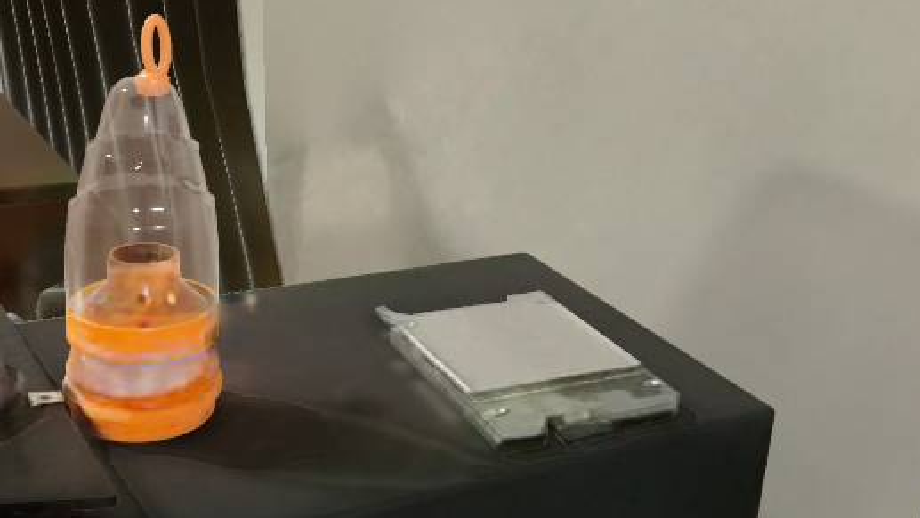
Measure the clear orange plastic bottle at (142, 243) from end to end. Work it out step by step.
True span ≈ 14.2 cm
Edge pixels: (142, 26), (142, 441)
Span in the image = 441 − 26 = 415 px
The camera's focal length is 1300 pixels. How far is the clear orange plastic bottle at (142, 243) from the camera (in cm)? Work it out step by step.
Depth = focal length × true span / span in the image = 1300 × 14.2 / 415 = 44.5 cm
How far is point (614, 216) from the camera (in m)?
0.77
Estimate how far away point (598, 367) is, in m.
0.53
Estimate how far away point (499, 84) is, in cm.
84.5
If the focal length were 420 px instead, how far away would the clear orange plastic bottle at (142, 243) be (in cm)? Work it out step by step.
Depth = focal length × true span / span in the image = 420 × 14.2 / 415 = 14.4 cm
